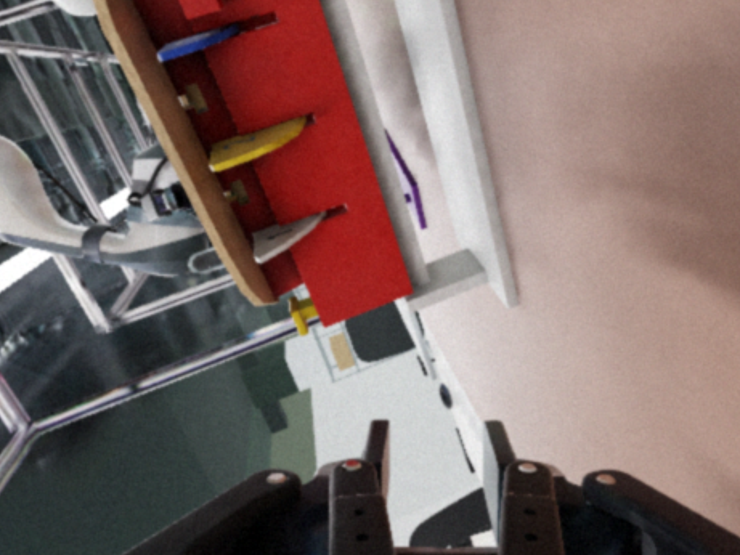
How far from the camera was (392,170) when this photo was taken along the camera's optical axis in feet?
1.467

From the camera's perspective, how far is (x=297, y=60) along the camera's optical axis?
1.248ft

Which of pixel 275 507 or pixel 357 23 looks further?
pixel 357 23

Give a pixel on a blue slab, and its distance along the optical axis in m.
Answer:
(209, 37), 0.338 m

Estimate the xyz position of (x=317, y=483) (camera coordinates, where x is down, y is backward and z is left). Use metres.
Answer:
(0.053, -0.154, 0.013)

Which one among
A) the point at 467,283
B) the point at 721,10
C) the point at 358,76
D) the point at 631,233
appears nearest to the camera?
the point at 721,10

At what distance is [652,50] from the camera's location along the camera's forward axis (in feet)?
0.565

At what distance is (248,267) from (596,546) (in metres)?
0.342

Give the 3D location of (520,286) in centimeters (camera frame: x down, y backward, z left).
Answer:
(0.6, -45.0, -12.7)

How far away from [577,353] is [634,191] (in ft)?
0.599

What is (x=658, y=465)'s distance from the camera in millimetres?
313

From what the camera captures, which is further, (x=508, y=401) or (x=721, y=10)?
(x=508, y=401)

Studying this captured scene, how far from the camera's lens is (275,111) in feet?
1.299

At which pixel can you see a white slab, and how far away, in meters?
[281, 238], 0.429 meters

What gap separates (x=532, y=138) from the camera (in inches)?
12.00

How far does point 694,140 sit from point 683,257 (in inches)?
2.10

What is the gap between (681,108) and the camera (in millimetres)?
170

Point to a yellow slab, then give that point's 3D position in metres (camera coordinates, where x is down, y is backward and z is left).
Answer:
[219,156], at (-0.085, -0.380, 0.101)

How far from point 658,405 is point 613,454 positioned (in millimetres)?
119

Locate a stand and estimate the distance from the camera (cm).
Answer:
(358, 175), 43.3 cm

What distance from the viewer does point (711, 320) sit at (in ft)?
0.667
